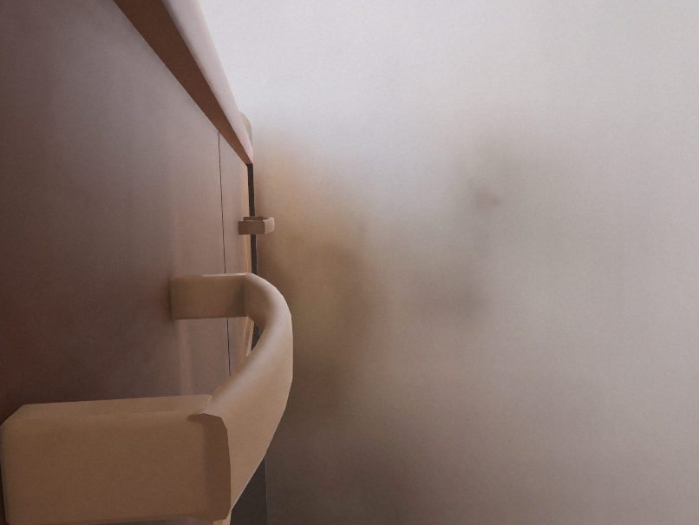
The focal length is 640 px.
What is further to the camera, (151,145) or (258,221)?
(258,221)

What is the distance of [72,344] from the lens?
0.070 metres

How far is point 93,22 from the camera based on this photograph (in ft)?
0.276

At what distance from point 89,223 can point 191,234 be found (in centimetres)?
10.1

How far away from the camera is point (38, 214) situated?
61 millimetres

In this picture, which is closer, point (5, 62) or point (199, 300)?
point (5, 62)

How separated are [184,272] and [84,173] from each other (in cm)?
8.6

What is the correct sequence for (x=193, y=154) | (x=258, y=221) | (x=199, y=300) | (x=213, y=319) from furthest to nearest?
(x=258, y=221) > (x=213, y=319) > (x=193, y=154) > (x=199, y=300)

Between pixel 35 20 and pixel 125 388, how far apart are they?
53 millimetres

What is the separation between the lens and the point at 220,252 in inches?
11.03

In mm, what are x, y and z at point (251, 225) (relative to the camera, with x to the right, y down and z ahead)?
(-66, -25, 436)

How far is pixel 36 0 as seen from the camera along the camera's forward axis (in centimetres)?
6.3

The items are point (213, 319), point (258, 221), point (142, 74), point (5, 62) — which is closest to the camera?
point (5, 62)

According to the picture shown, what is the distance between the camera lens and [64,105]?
71mm

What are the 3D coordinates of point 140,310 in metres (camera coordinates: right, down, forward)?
(-0.035, 0.008, 0.106)

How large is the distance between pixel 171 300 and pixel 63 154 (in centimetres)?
7.2

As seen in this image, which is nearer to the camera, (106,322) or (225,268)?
(106,322)

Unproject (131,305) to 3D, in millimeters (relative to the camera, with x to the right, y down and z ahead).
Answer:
(-34, 7, 100)

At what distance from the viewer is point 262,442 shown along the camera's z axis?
0.204ft

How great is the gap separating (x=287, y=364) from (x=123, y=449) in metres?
0.031

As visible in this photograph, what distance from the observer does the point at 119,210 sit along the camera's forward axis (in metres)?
0.095

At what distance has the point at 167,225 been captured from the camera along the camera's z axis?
0.139 metres

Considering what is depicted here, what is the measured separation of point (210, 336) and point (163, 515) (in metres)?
0.172
